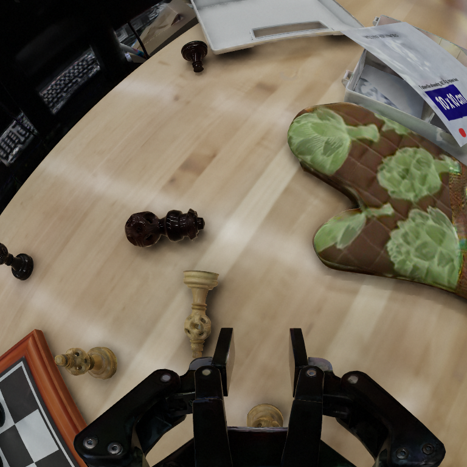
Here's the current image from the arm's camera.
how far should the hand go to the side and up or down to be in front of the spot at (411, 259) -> Just 0.124 m to the right and 0.022 m up.
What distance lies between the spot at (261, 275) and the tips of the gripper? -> Looks like 0.086 m.
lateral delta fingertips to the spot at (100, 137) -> For the spot at (100, 137): 0.194 m to the left.
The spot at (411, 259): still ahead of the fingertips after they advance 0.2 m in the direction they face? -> No
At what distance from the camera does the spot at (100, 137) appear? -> Looks like 0.320 m.
